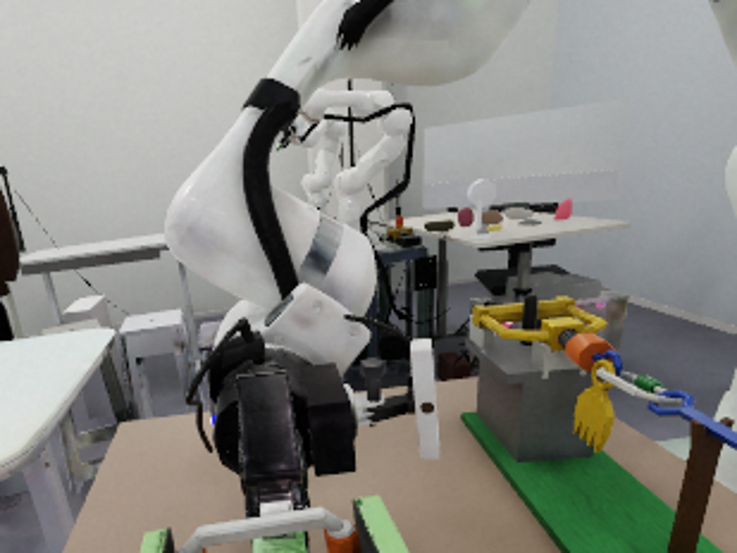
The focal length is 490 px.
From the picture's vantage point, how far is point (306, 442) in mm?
297

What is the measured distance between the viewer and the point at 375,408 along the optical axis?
33.1 centimetres

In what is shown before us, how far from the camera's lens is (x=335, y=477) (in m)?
0.49

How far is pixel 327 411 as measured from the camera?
0.938 feet

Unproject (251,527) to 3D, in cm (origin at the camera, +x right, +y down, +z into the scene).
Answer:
(-3.5, 7.4, 12.7)

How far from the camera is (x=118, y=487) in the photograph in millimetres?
454

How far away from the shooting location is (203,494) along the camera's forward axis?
449mm

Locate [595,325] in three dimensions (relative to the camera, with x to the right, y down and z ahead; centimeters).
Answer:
(18.6, 5.8, 50.8)

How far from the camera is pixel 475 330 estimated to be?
568mm

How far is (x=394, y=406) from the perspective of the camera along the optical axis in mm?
336

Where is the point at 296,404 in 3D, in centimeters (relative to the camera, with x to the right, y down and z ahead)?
(-4.8, 8.3, 29.1)

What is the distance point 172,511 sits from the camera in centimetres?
42.0
